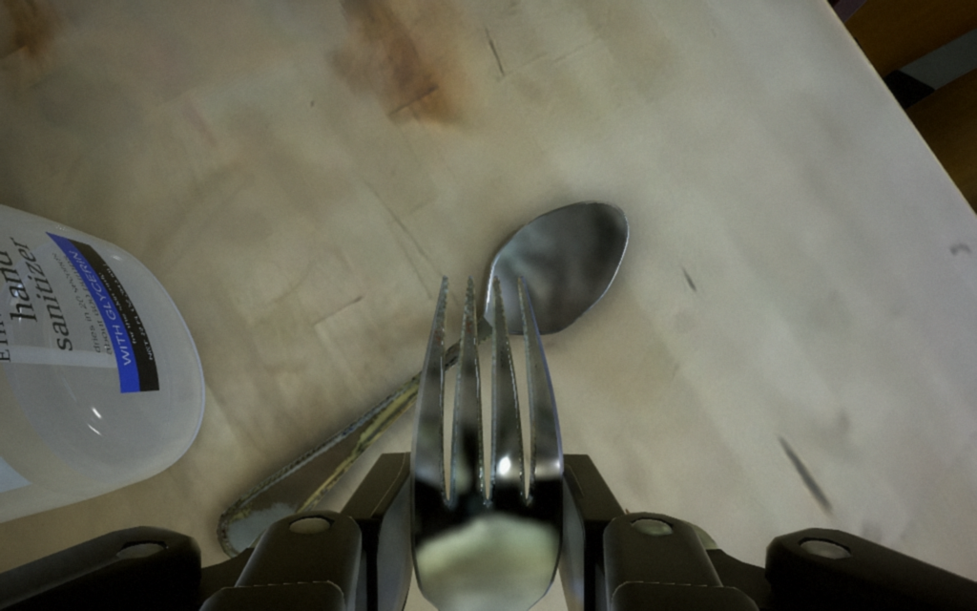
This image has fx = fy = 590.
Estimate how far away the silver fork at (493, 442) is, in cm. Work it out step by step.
True size ~ 2.6 cm
Endpoints: (411, 442), (561, 442)
Size in pixels = 561 - 411 = 150 px
Distance = focal length * true size / size in pixels = 590 * 2.6 / 150 = 10.2 cm
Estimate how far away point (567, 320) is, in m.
0.229
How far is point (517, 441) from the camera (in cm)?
10.4
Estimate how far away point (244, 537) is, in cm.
22.4
